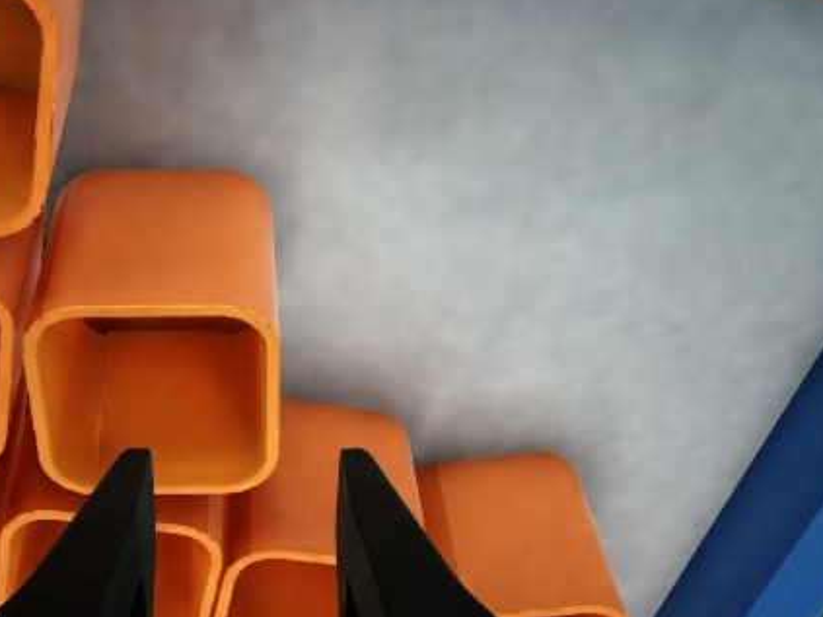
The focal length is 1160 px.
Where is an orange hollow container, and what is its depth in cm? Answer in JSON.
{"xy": [102, 333], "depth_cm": 18.2}
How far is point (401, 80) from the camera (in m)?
0.16
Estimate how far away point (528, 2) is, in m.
0.15
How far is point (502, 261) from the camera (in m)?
0.18
